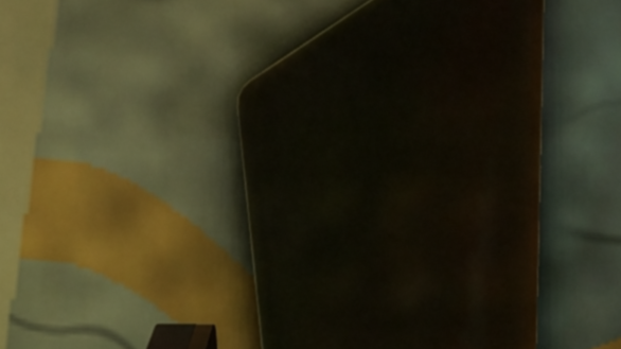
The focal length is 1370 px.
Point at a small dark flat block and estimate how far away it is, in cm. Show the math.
Pixel: (404, 250)
Endpoints: (243, 171), (540, 178)
Size in pixels = √((540 - 243)² + (178 - 171)²) = 297 px
Physical size ≈ 5.1 cm
Depth = focal length · physical size / size in pixels = 1370 · 5.1 / 297 = 23.5 cm
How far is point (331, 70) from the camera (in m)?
0.232
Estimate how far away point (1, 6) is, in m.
0.236
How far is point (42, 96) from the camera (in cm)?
23.7
